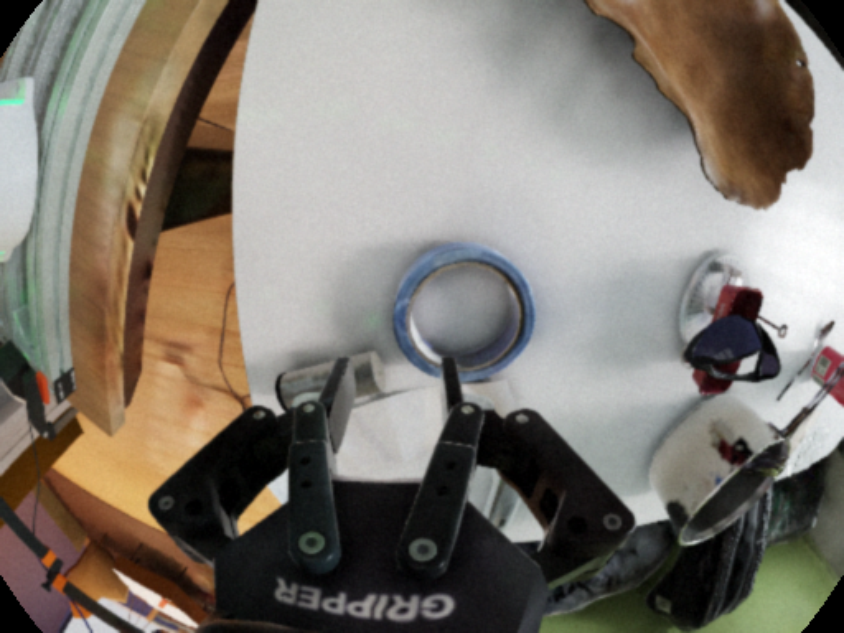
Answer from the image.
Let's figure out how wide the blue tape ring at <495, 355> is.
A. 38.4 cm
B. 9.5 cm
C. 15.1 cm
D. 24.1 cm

B. 9.5 cm

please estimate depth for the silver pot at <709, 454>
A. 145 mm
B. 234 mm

B. 234 mm

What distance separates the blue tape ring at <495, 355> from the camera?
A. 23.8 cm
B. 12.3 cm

A. 23.8 cm

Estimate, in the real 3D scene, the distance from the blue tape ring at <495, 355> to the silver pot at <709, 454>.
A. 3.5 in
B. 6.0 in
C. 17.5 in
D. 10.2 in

D. 10.2 in

